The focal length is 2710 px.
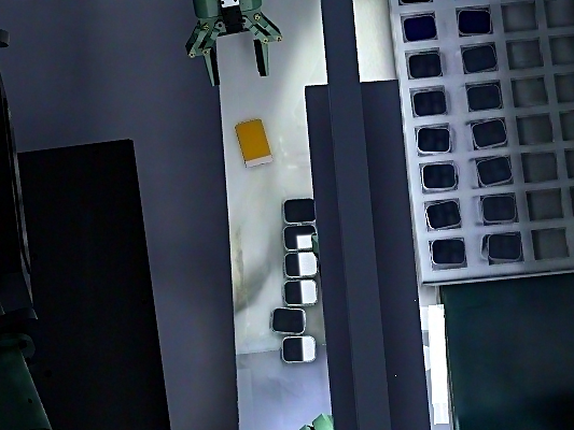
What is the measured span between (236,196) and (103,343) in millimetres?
452

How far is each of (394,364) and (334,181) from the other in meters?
0.250

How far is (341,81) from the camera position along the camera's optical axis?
3.467m

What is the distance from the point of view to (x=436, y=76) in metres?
3.854

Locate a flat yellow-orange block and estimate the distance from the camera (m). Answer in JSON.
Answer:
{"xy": [257, 146], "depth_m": 3.902}

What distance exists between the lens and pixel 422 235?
380.0 cm

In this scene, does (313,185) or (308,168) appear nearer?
(313,185)

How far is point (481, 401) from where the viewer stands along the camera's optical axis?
12.517 feet

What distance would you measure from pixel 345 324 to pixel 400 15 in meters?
0.624

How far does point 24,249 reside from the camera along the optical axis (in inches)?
131.83

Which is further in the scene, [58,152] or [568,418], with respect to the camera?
[58,152]

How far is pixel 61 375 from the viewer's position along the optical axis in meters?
4.204

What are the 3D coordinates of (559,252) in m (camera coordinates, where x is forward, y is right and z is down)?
(3.812, 0.383, 0.052)

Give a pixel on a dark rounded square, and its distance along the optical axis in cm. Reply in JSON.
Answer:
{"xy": [469, 23], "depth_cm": 387.2}

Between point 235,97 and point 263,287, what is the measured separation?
285 millimetres

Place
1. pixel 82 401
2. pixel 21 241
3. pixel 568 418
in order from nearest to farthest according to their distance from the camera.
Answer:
pixel 21 241 < pixel 568 418 < pixel 82 401

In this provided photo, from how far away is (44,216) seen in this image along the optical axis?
4263mm

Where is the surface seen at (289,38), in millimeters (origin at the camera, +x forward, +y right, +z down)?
(3947, 3, -258)

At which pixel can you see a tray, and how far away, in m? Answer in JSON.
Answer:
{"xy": [539, 51], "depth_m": 3.877}

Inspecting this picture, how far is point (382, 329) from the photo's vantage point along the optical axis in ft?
11.231
